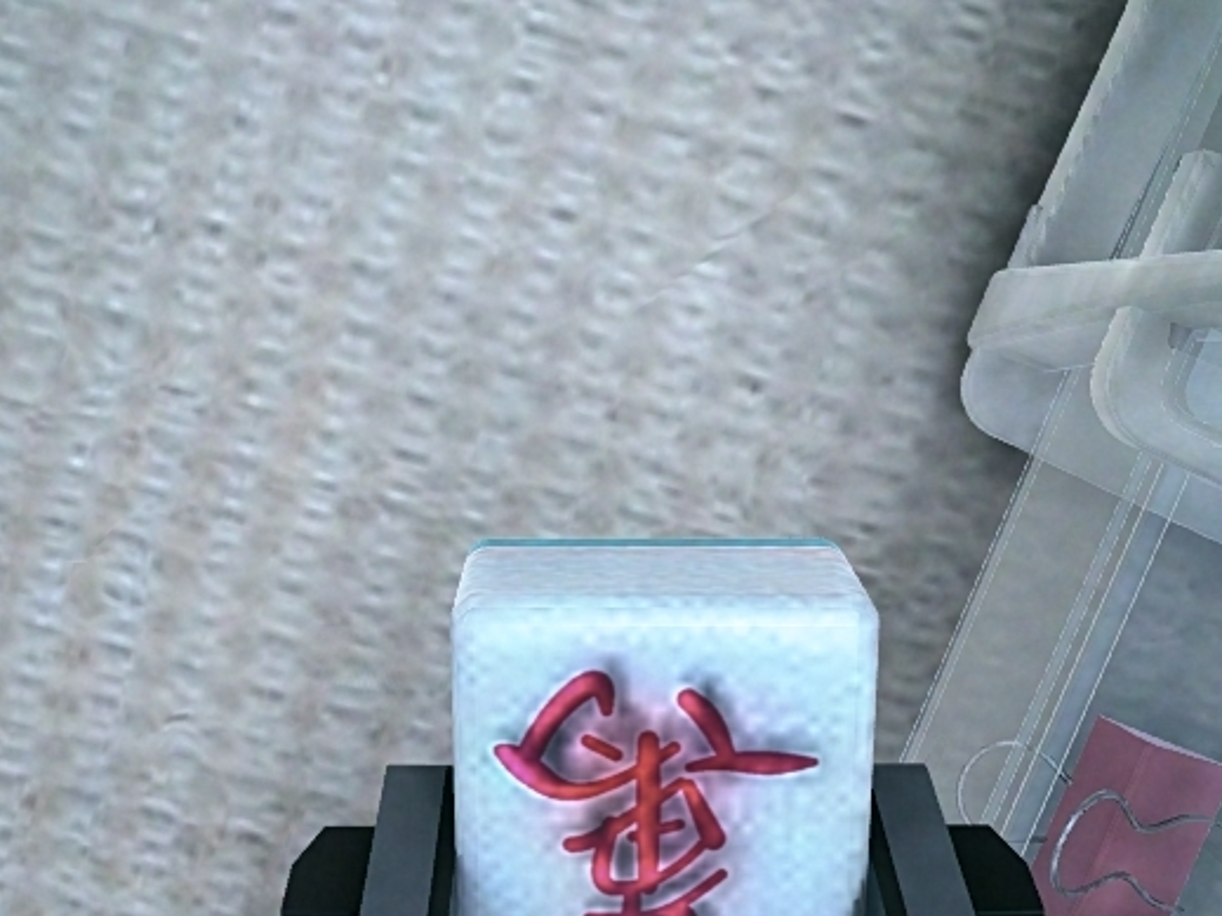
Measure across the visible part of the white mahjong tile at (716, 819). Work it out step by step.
Actual size ~ 3.2 cm
Endpoints: (455, 819), (868, 819)
Apparent size = 868 - 455 = 413 px
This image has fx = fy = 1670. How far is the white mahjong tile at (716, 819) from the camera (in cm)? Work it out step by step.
Depth = focal length * actual size / apparent size = 1670 * 3.2 / 413 = 12.9 cm
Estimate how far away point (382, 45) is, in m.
0.238
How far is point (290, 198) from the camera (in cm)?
24.1
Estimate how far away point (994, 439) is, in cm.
24.8
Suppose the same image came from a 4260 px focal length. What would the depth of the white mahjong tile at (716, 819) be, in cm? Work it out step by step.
Depth = focal length * actual size / apparent size = 4260 * 3.2 / 413 = 33.0 cm
